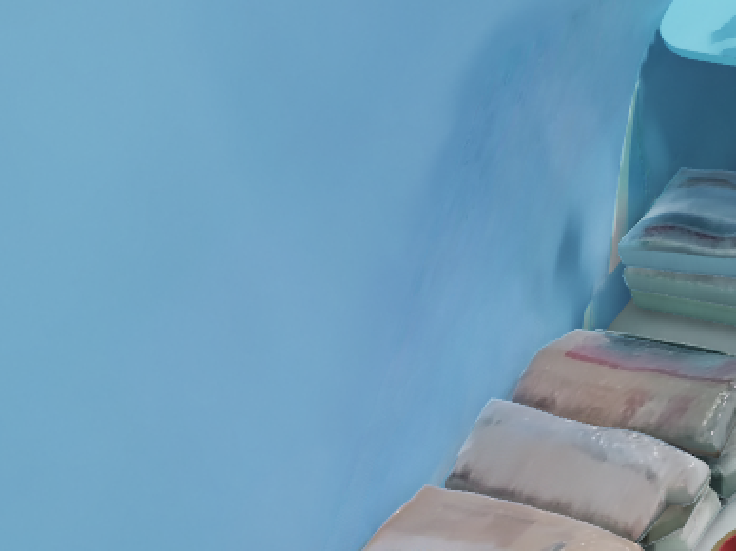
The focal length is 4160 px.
Give the depth of the spot at column 425, row 276 relative to the camera. Answer: Depth: 445 centimetres.
How much distance separates the camera from the wrapped parcel @ column 624, row 506? Answer: It's roughly 432 centimetres from the lens.
How far does the spot at column 731, row 365 lie from the point of view of this shot? Answer: The depth is 448 centimetres.
